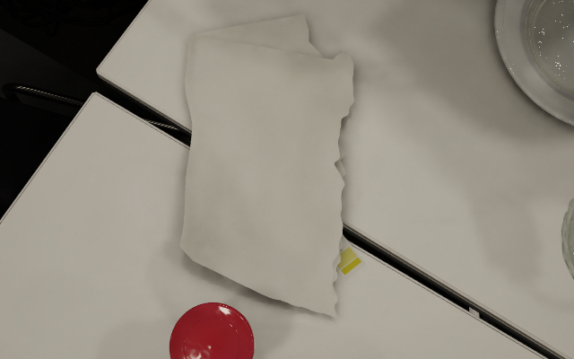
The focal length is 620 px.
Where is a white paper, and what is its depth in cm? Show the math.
Position in the image: (287, 228)
Edge pixels: (253, 289), (274, 19)
Size in pixels = sqrt((274 - 253)^2 + (289 - 19)^2) = 271 px
Physical size ≈ 23.1 cm
Distance from the camera = focal length * physical size / size in pixels = 620 * 23.1 / 271 = 52.8 cm
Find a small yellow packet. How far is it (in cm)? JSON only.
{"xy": [353, 258], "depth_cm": 49.7}
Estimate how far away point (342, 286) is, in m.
0.492
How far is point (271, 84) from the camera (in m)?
0.523
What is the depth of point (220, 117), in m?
0.514
